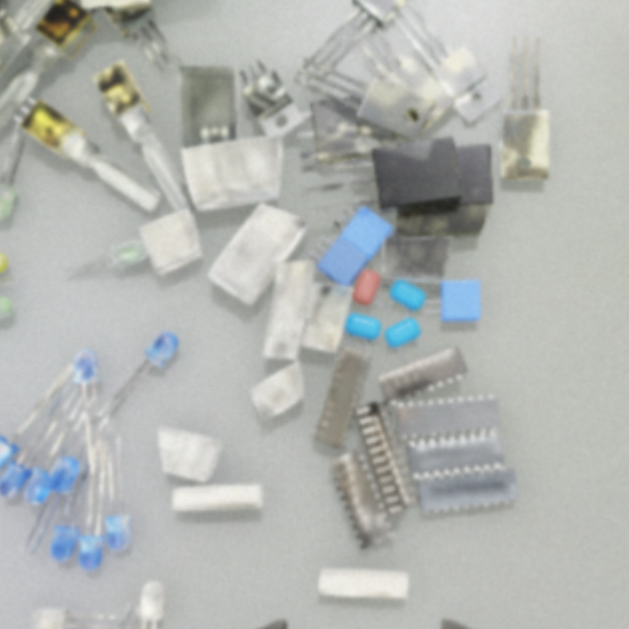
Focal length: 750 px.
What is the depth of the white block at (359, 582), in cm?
17.9
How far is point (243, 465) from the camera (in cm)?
19.3
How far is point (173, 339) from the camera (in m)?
0.190
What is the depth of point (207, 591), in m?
0.190
